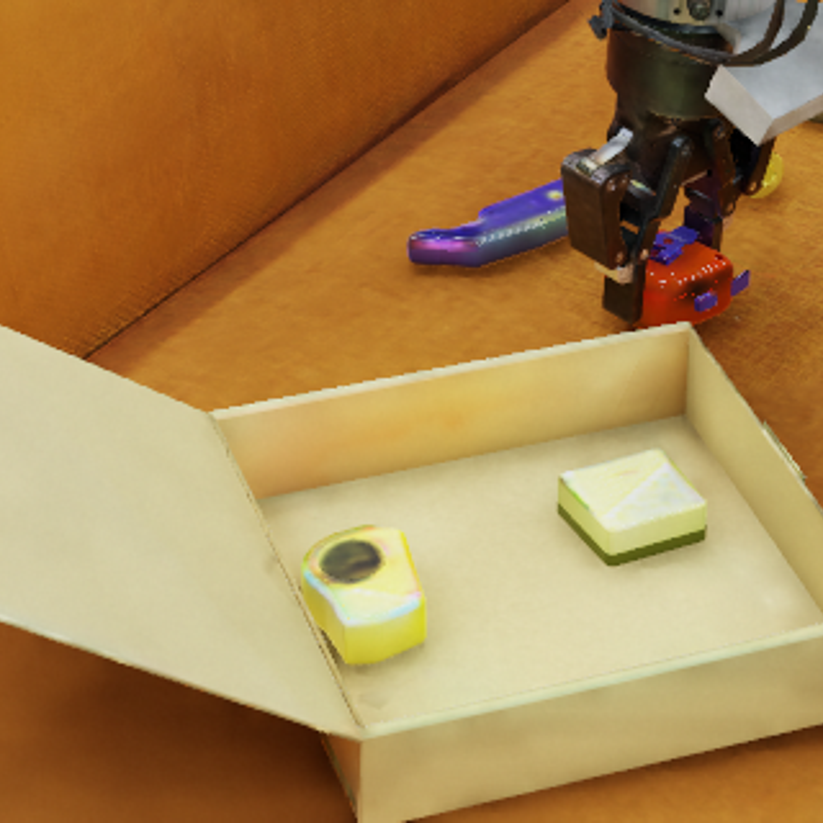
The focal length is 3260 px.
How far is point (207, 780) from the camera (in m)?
1.37
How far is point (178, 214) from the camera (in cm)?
168.9
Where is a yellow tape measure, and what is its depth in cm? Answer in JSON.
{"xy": [345, 600], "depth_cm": 142.1}
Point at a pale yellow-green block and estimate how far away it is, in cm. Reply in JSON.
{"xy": [605, 505], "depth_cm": 148.9}
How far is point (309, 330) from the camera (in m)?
1.66
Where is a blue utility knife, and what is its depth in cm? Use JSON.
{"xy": [477, 248], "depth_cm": 169.6}
